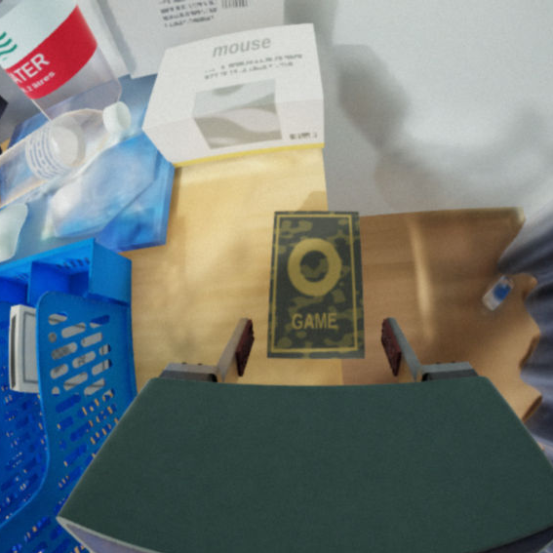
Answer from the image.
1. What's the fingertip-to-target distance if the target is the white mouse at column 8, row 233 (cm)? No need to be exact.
33 cm
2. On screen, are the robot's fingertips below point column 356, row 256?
yes
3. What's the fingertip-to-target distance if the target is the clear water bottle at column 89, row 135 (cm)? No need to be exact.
27 cm
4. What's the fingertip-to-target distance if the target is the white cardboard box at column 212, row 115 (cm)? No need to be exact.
18 cm
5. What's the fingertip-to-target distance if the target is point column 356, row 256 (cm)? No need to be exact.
5 cm
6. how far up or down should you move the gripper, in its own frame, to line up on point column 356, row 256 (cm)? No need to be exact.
up by 4 cm
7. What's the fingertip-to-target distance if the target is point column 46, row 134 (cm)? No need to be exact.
31 cm
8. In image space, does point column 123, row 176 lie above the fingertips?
yes
